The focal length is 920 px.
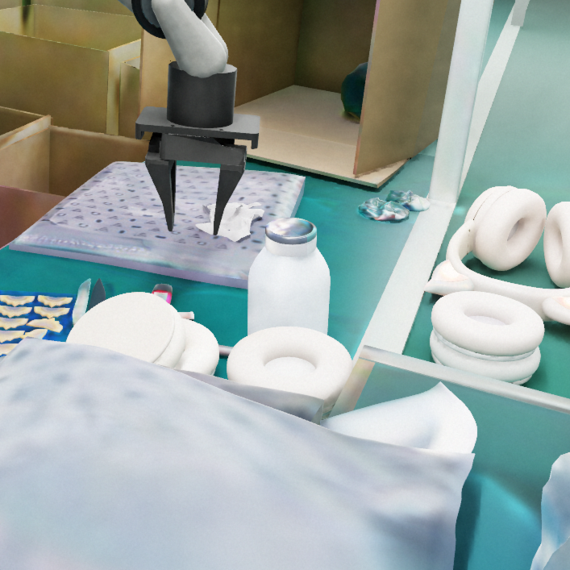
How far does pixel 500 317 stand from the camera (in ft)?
2.70

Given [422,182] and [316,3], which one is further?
[316,3]

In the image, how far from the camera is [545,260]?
1032mm

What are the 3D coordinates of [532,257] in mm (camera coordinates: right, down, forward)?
(288, -32, 1085)

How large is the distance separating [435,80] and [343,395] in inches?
34.20

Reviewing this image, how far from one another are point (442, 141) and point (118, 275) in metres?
0.50

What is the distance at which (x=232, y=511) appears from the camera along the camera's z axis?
16.46 inches

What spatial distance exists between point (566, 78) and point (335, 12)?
0.78m

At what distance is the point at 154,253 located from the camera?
36.22 inches

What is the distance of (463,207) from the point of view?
4.033 ft

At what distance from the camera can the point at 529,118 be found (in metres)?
1.78

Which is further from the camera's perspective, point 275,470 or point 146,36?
point 146,36

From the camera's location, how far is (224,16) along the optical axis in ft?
4.72

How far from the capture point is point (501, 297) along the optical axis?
0.83 m

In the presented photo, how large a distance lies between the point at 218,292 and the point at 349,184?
41.9cm

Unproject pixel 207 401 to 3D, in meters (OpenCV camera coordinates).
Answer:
(-0.043, 0.064, 0.508)

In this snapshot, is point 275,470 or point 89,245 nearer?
point 275,470
